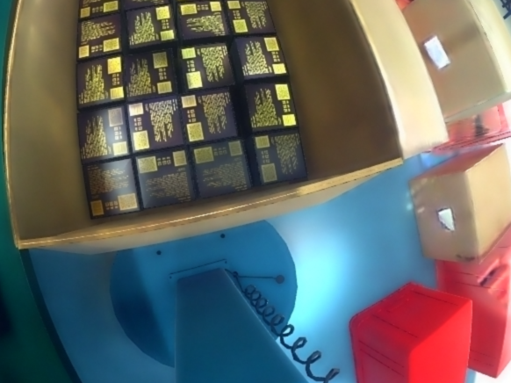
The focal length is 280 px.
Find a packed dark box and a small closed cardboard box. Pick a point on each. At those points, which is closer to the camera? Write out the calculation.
Packed dark box: at (222, 159), depth: about 46.7 cm
Small closed cardboard box: at (446, 201), depth: about 104.2 cm
Compare the depths: 46.7 < 104.2
Closer: packed dark box
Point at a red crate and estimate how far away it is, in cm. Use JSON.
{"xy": [425, 360], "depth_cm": 70.4}
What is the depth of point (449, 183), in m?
1.01
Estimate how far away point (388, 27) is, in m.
0.35
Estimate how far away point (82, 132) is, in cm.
42.2
